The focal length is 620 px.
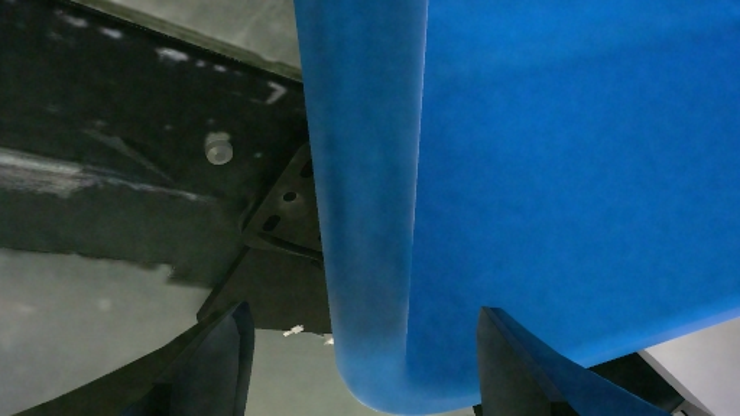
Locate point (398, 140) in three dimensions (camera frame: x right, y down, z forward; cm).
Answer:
(0.4, -1.1, 9.8)

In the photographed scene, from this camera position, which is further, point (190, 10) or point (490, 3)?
point (490, 3)

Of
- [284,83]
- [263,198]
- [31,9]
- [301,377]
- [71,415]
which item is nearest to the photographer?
[71,415]

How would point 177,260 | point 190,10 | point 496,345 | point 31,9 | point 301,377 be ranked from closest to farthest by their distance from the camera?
point 496,345, point 31,9, point 190,10, point 177,260, point 301,377

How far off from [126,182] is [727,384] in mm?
461

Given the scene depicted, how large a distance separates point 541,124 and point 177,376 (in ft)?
0.623

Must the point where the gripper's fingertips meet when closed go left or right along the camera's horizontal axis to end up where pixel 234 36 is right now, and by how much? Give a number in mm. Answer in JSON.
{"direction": "left", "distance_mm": 46}

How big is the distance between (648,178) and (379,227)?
15.8cm

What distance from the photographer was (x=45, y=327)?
299mm

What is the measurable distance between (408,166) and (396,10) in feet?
0.098

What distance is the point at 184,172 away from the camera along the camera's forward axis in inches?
9.94

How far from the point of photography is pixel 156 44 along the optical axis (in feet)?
0.682

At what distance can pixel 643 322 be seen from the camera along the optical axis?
0.653 feet

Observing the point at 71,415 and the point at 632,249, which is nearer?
the point at 71,415

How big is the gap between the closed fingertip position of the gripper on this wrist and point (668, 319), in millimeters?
115

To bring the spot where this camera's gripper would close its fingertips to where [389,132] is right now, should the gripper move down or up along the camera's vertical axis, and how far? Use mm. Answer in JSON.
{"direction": "up", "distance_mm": 31}

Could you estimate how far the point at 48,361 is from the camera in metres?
0.321

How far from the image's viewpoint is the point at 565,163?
0.235 metres

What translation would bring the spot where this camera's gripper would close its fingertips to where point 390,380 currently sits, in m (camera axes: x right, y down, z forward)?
(0.007, 0.025, 0.020)

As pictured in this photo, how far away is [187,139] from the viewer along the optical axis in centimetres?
24.1

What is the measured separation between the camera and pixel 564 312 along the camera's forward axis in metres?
0.200

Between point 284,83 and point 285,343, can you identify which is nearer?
point 284,83

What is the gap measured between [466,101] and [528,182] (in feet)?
0.147

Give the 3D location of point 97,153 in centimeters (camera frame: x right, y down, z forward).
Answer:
(-10.2, -2.0, 23.3)

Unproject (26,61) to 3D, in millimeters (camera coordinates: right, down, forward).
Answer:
(-110, -47, 198)

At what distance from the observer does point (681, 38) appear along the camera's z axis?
276mm

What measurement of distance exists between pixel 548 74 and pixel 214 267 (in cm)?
17.8
